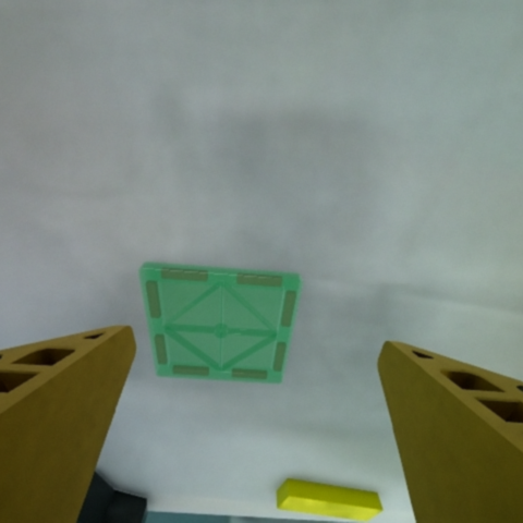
[request] From the wrist camera, does the green magnetic tile show up left or right of the gripper?
[reply] Left.
[request] From the wrist camera, does the yellow block show up left or right of the gripper?
[reply] Right.
[request] From the wrist camera, does point 207,403 show up left or right of the gripper?
[reply] Left.
[request] From the wrist camera, does point 156,246 show up left or right of the gripper?
[reply] Left.
[request] From the wrist camera, does point 366,398 show up left or right of the gripper?
[reply] Right.
[request] How much does the wrist need to advance for the fingertips to be even with the yellow block?
[reply] Roughly 0.028 m.
[request] What depth does the camera see the green magnetic tile at?
[reply] Roughly 0.124 m.
